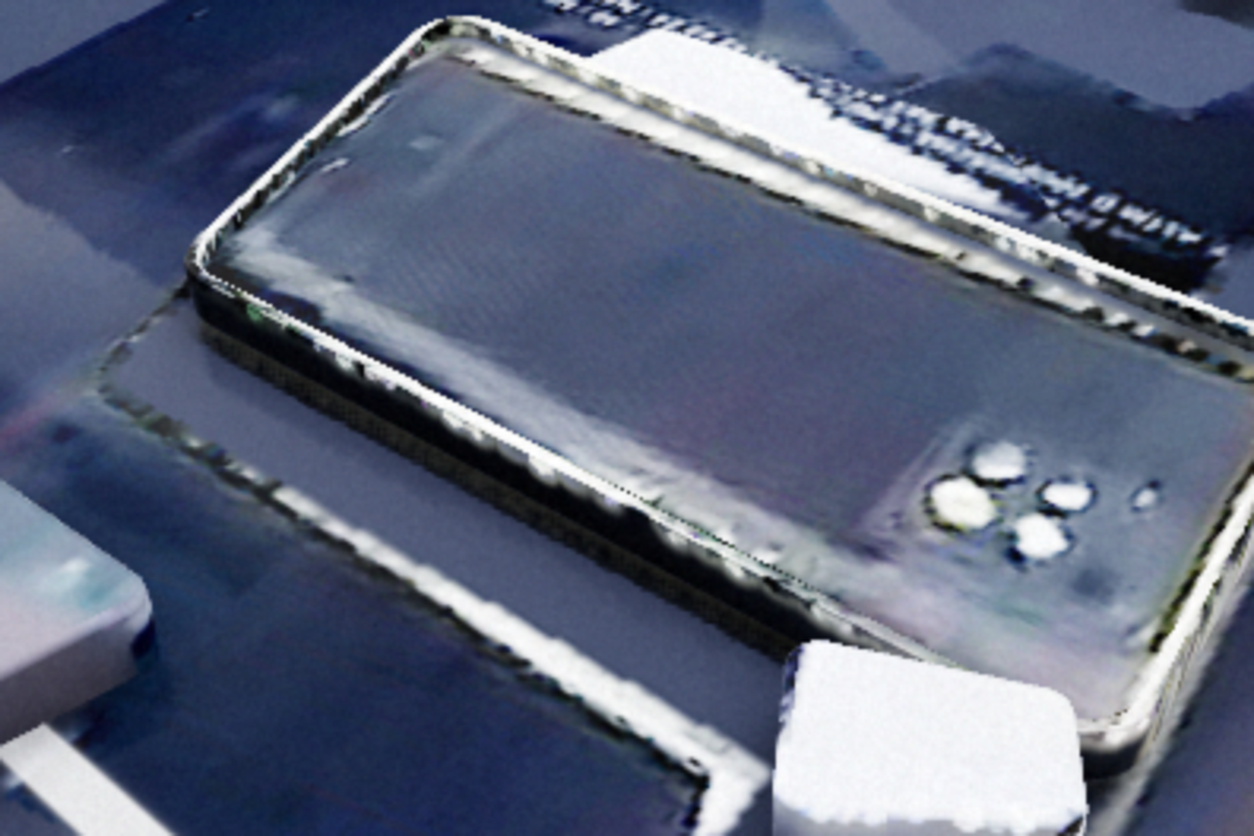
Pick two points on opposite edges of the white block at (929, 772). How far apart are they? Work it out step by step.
Real size ~ 3.4 cm
Endpoints: (776, 761), (1082, 784)
Size in pixels = sqrt((1082 - 776)**2 + (784 - 761)**2) = 307 px
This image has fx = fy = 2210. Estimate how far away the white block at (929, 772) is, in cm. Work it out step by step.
Distance = focal length * real size / size in pixels = 2210 * 3.4 / 307 = 24.5 cm
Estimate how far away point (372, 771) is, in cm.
28.5
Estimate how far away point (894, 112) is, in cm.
36.9
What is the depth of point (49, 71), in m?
0.425
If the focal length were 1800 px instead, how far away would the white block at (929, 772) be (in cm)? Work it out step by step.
Distance = focal length * real size / size in pixels = 1800 * 3.4 / 307 = 19.9 cm
